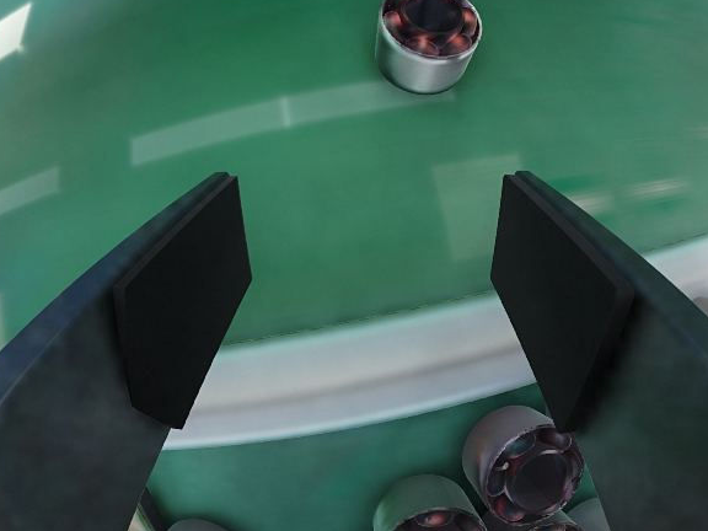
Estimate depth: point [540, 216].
It's roughly 6.7 centimetres from the lens.
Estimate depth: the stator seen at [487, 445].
It's roughly 14.0 centimetres from the lens.
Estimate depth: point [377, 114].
It's roughly 17.5 centimetres from the lens.
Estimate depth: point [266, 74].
It's roughly 17.6 centimetres from the lens.
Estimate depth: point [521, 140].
It's roughly 17.5 centimetres from the lens.
